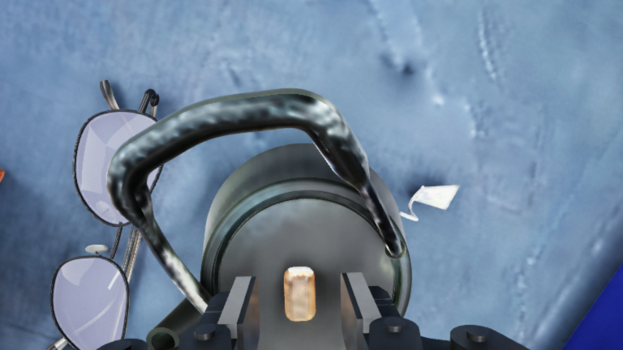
* **the black framed eyeglasses at pixel [106, 297] camera range:** 21 cm.
* **the dark teapot at pixel [329, 174] camera range:** 17 cm.
* **the point at [565, 266] camera range:** 23 cm.
* **the point at [273, 59] camera range:** 21 cm.
